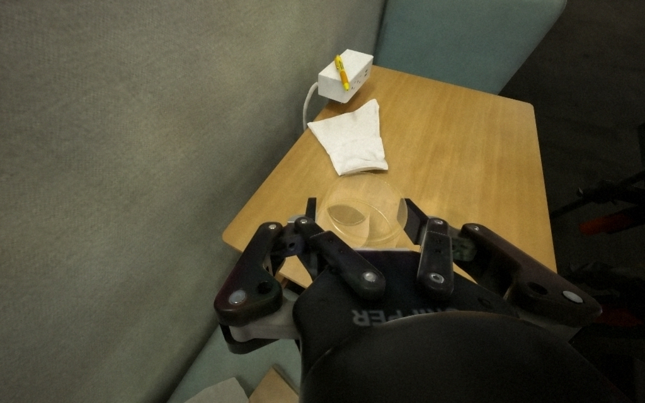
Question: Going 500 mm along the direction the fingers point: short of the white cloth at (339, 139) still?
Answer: nope

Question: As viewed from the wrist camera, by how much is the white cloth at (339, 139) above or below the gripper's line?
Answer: 23 mm up in the tool frame.

